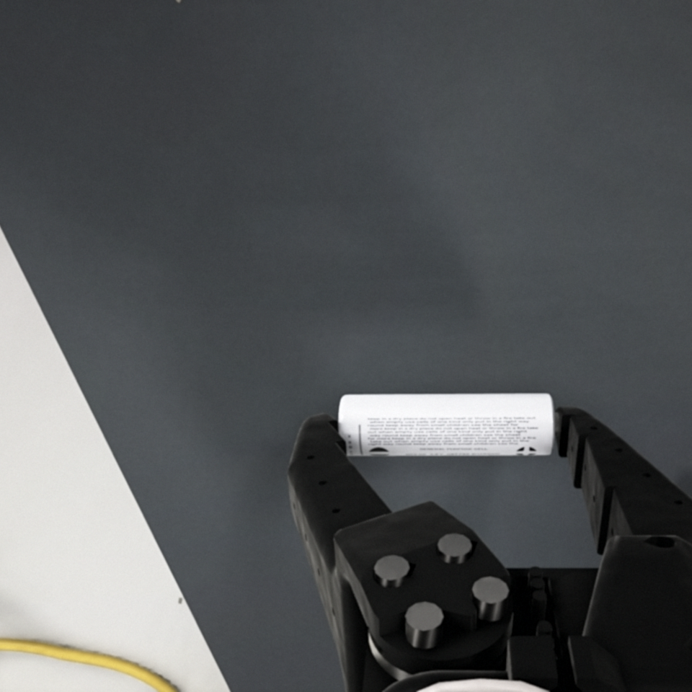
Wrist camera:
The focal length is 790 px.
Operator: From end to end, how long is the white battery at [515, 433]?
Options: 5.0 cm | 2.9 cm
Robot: 5.0 cm
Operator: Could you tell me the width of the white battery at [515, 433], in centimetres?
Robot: 1.4 cm
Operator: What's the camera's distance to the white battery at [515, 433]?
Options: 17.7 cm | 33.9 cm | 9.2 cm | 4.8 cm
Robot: 17.7 cm
